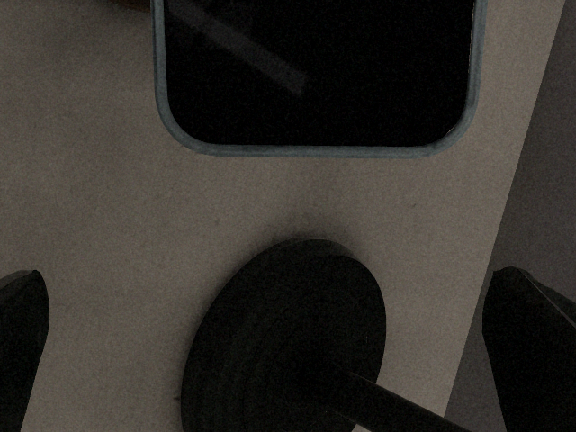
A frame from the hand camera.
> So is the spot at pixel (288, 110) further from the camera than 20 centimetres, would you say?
no
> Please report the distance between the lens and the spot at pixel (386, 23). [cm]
Approximately 16.4 centimetres.
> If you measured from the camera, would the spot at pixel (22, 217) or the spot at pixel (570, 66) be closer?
The spot at pixel (22, 217) is nearer the lens.
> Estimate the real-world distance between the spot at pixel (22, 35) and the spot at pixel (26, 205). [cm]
My estimate is 5.0 centimetres.
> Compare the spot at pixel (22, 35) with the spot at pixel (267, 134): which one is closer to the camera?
The spot at pixel (267, 134) is nearer.
